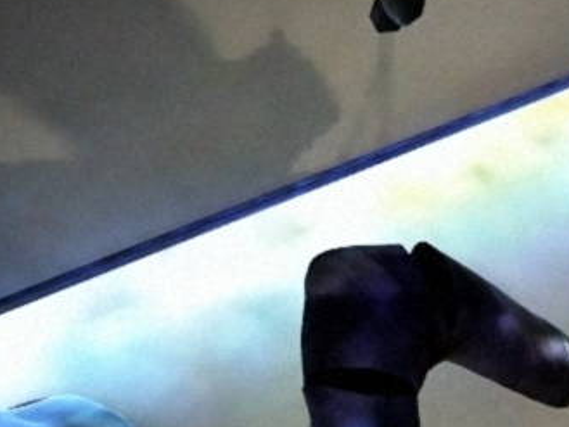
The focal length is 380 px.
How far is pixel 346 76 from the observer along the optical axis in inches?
10.10

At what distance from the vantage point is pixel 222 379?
342 mm

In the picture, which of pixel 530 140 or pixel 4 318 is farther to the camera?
pixel 4 318

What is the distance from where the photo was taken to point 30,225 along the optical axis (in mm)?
309

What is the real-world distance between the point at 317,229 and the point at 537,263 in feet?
0.697

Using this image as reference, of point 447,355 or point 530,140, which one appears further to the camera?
point 530,140

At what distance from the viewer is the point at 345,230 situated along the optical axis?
1.209ft

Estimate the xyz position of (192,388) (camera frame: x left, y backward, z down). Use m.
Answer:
(0.074, -0.347, 0.155)

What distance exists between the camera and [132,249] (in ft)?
1.169

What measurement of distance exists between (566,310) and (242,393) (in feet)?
0.963

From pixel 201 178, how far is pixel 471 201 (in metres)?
0.247

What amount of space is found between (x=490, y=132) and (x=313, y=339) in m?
0.316

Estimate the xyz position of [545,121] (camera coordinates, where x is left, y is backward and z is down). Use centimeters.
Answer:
(-28.0, -35.6, -9.9)

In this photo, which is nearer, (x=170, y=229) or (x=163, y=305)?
(x=170, y=229)

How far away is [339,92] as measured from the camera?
267 mm

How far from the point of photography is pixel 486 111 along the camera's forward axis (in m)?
0.320

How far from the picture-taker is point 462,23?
0.786 ft

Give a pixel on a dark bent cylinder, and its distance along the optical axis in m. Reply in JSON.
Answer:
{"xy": [357, 293], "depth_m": 0.186}
